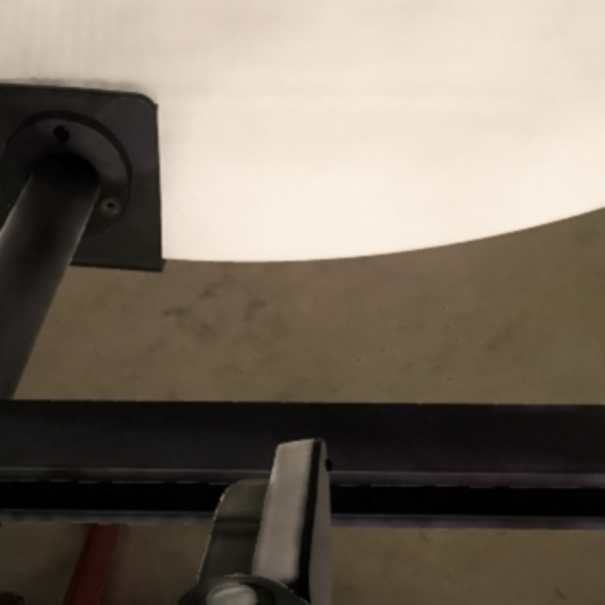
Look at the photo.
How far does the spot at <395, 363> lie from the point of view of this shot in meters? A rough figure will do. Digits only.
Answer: 1.4
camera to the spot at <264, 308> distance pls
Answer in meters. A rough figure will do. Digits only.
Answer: 1.4
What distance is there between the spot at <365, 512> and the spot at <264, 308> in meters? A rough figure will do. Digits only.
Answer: 1.1
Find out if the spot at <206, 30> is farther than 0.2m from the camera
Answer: Yes.
